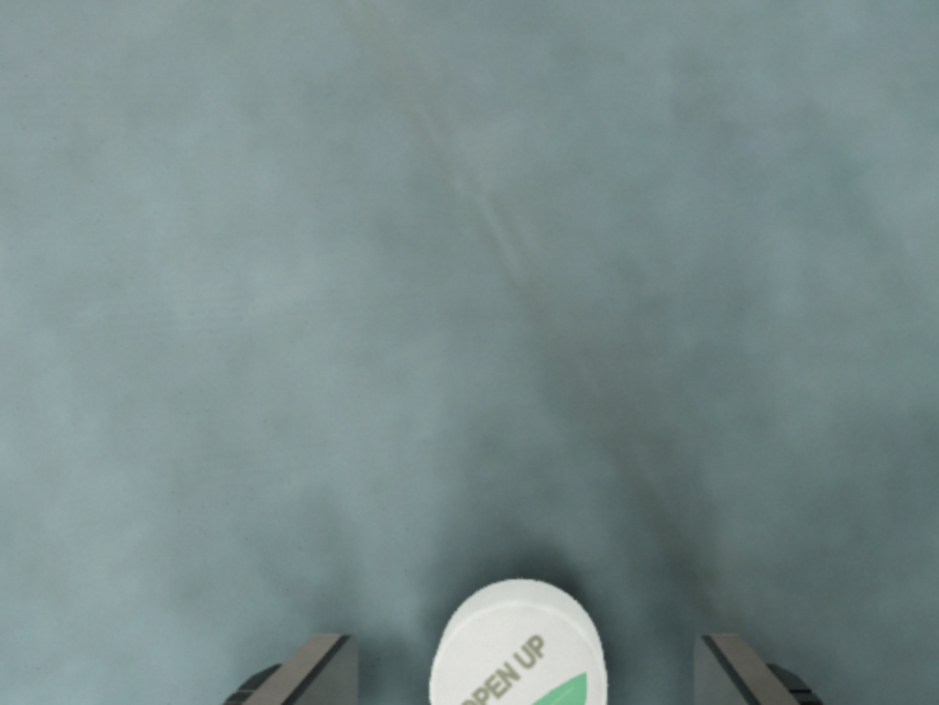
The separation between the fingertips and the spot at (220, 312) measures 9.1 cm.
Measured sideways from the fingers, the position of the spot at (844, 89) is 6.2 cm to the right.
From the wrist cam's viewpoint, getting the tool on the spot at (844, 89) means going up.
